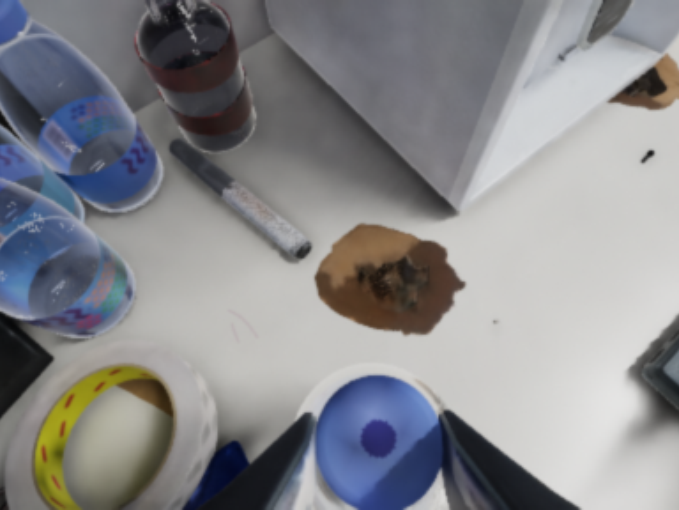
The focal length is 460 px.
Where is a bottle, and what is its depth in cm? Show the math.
Position in the image: (207, 101)
Endpoints: (157, 89), (242, 65)
Span in the image = √((242 − 157)² + (89 − 65)²) = 88 px
Real span ≈ 6.0 cm
Distance = focal length × real span / span in the image = 460 × 6.0 / 88 = 31.4 cm
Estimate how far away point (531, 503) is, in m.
0.077
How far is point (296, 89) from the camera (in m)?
0.401
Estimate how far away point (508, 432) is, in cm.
28.9
